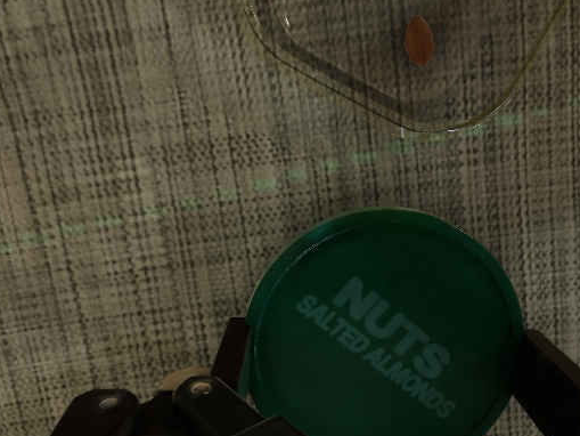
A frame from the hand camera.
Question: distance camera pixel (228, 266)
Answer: 18.0 centimeters

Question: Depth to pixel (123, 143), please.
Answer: 16.9 centimeters

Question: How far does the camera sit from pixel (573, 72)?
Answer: 16.2 centimeters

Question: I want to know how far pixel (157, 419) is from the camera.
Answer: 10.6 centimeters

